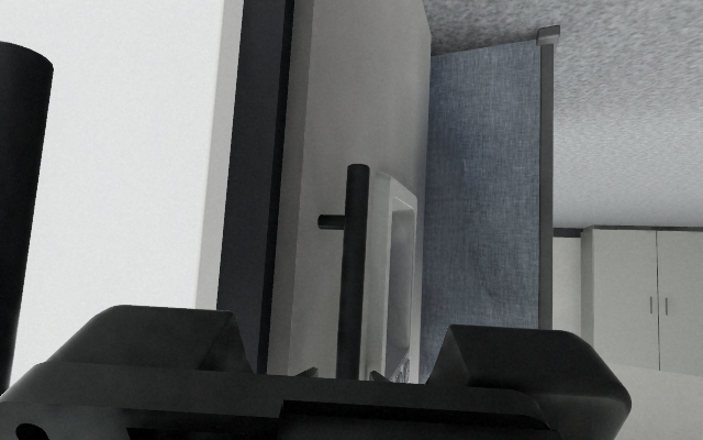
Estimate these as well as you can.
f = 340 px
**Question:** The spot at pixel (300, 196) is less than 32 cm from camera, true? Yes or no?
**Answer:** yes

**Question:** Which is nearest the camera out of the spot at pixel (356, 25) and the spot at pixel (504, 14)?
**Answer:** the spot at pixel (356, 25)

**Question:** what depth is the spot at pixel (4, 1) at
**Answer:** 9.1 cm

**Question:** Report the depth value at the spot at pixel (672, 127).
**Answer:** 84.0 cm

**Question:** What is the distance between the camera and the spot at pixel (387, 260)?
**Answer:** 26.0 cm

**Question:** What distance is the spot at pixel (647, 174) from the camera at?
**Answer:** 128.6 cm

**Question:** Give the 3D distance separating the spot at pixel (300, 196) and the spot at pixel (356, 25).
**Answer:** 13.5 cm

